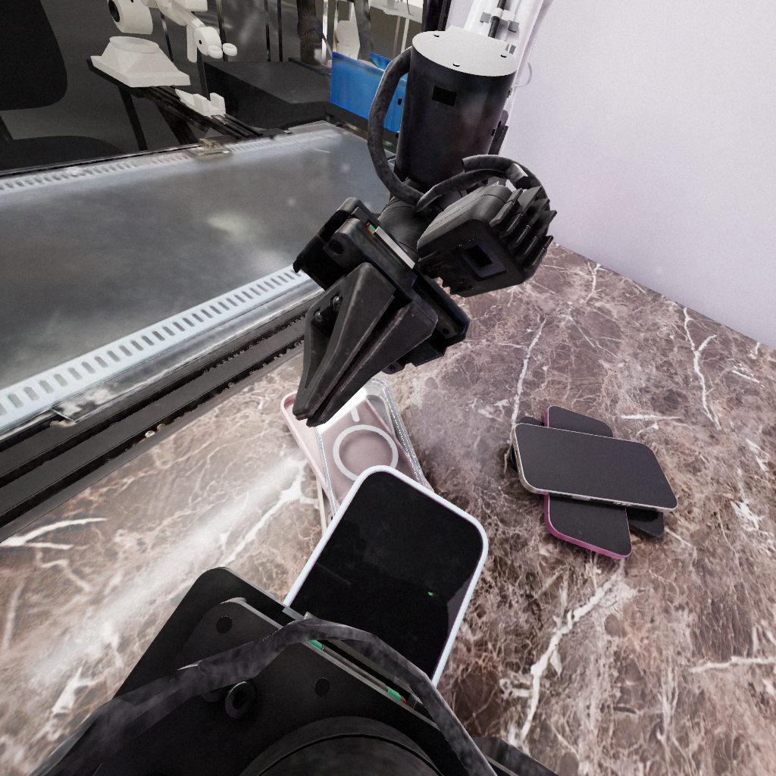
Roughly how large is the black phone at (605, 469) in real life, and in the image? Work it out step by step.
True size ≈ 14.9 cm
Opposite edges: (515, 456), (666, 479)
Size in the image = sqrt((666 - 515)^2 + (479 - 456)^2) = 153 px
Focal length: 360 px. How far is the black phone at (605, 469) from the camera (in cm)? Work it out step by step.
Depth = focal length * true size / size in the image = 360 * 14.9 / 153 = 35.1 cm
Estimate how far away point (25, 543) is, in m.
0.241
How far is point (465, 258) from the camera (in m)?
0.148
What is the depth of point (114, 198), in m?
0.514
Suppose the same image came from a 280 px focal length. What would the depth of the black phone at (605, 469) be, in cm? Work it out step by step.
Depth = focal length * true size / size in the image = 280 * 14.9 / 153 = 27.3 cm
